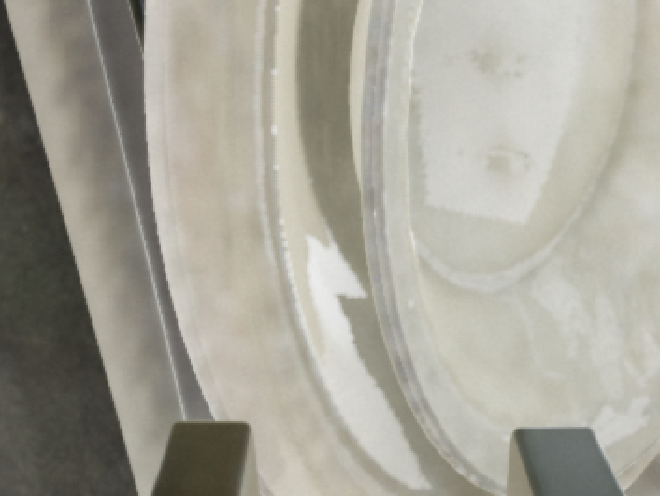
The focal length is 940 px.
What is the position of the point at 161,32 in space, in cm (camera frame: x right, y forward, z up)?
(-2.0, 11.6, 2.6)

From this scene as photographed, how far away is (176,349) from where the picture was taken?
222 mm

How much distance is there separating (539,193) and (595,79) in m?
0.03

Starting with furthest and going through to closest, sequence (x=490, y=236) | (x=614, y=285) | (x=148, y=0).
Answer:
(x=614, y=285) > (x=490, y=236) > (x=148, y=0)

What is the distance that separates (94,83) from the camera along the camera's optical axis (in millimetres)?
166

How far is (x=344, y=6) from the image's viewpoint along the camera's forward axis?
0.18m

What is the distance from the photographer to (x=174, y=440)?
82 millimetres

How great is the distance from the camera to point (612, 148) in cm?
25.9

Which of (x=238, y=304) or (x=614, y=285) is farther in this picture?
(x=614, y=285)

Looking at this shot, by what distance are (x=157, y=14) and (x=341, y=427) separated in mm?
71

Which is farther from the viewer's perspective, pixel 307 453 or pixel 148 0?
pixel 307 453

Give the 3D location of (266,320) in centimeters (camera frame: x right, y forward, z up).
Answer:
(-0.9, 13.2, -1.0)

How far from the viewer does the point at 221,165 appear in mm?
122

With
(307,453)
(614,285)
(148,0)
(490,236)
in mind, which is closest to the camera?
(148,0)

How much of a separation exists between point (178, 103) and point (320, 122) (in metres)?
0.07

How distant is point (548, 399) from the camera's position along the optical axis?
21.4 cm

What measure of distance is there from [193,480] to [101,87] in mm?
107

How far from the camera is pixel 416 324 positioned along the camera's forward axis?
153mm

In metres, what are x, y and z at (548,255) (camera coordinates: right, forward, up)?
(0.058, 0.247, -0.002)

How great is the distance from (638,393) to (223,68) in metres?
0.15

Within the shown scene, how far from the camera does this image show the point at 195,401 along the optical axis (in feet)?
0.76

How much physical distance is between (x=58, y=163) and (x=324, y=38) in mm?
54
